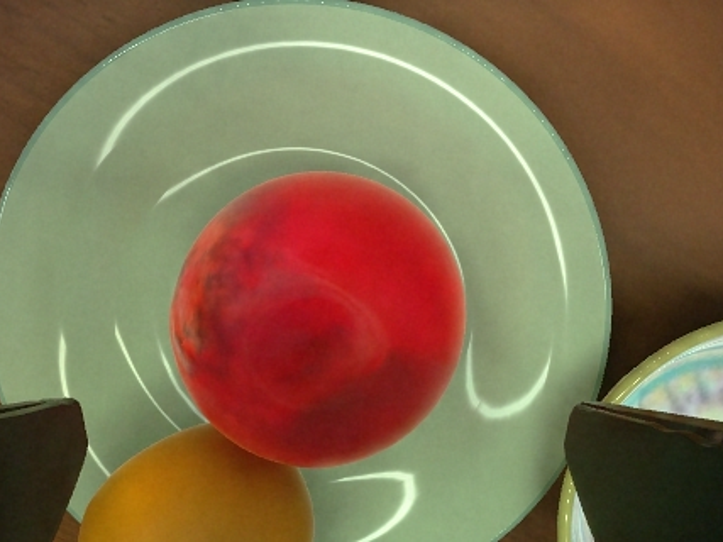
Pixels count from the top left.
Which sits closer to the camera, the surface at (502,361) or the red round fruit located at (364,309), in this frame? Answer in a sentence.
Between the surface at (502,361) and the red round fruit located at (364,309), the one closer to the camera is the red round fruit located at (364,309).
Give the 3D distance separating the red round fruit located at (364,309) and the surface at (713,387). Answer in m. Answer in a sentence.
A string stretched from the red round fruit located at (364,309) to the surface at (713,387) would measure 0.141 meters.
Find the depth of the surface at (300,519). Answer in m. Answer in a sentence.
Looking through the camera, the surface at (300,519) is about 0.180 meters away.
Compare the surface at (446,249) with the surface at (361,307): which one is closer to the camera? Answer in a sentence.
Weighing the surface at (446,249) against the surface at (361,307) for camera distance, the nearer is the surface at (361,307).
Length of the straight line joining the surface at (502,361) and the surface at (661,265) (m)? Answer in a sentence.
The segment joining the surface at (502,361) and the surface at (661,265) has a length of 0.063 meters.
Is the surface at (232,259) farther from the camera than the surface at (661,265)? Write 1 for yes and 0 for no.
0
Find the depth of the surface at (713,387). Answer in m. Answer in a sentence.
Along the camera's viewing axis, the surface at (713,387) is 0.223 meters out.
